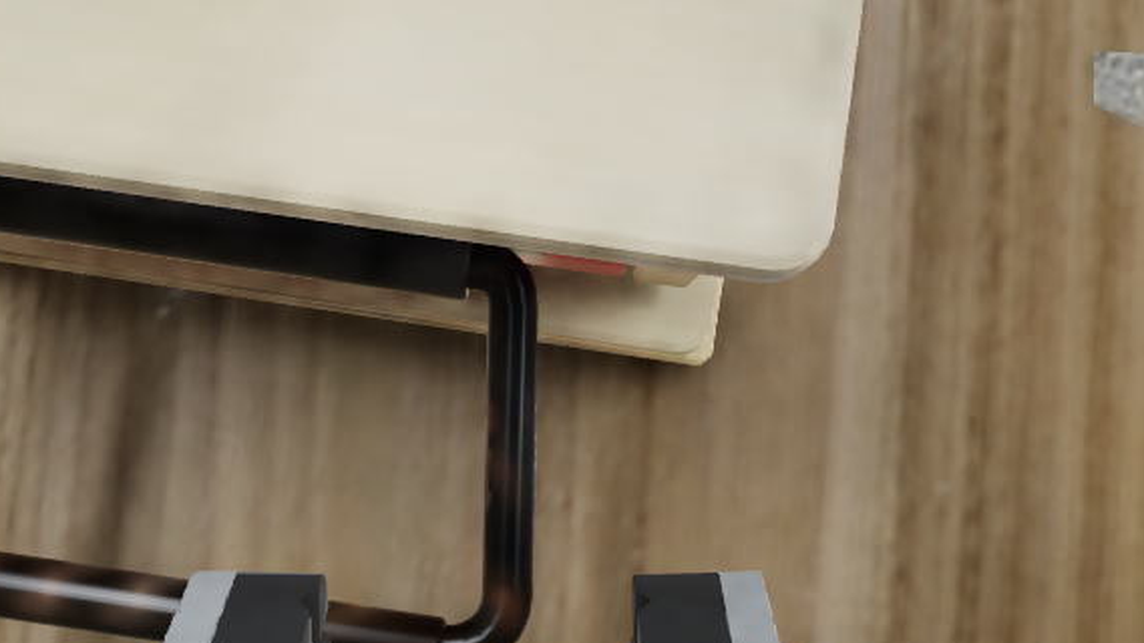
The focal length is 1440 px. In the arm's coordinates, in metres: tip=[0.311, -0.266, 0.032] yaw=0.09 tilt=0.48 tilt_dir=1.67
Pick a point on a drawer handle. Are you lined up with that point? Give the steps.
Drawer handle: at (69, 589)
Spot straight below the gripper: (492, 591)
Offset right in the picture ≈ -0.057 m
Offset up in the picture ≈ 0.000 m
Picture right, in the arm's axes = (cos(yaw), sin(yaw)) = (cos(0.09), sin(0.09)) = (0.996, 0.090)
Picture up, in the arm's axes = (-sin(yaw), cos(yaw)) = (-0.090, 0.996)
Move = offset right × picture right + offset up × picture up = -0.057 × (0.996, 0.090) + 0.000 × (-0.090, 0.996) = (-0.057, -0.005) m
Goal = tip + move = (0.311, -0.266) + (-0.057, -0.005) = (0.254, -0.271) m
Distance to move = √((-0.057)² + (-0.005)²) = 0.057 m
Lined up (within 0.02 m)? 0.057 ≥ 0.02, so no
